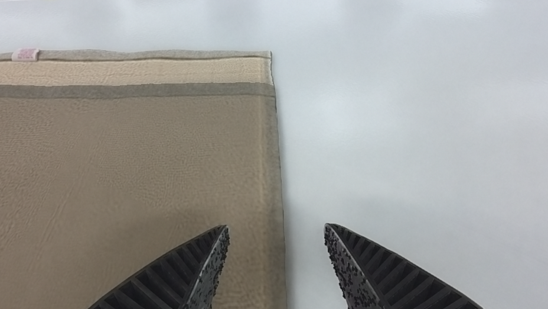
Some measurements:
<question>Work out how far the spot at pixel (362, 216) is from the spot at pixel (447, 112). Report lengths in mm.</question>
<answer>139</answer>
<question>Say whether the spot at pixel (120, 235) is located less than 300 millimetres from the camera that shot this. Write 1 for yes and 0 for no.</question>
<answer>1</answer>
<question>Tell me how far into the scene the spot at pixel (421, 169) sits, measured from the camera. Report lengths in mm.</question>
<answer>166</answer>
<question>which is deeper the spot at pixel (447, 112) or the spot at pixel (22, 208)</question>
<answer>spot at pixel (447, 112)</answer>
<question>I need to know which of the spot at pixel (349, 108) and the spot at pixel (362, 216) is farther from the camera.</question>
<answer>spot at pixel (349, 108)</answer>
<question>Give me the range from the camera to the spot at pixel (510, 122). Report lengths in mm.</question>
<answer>190</answer>
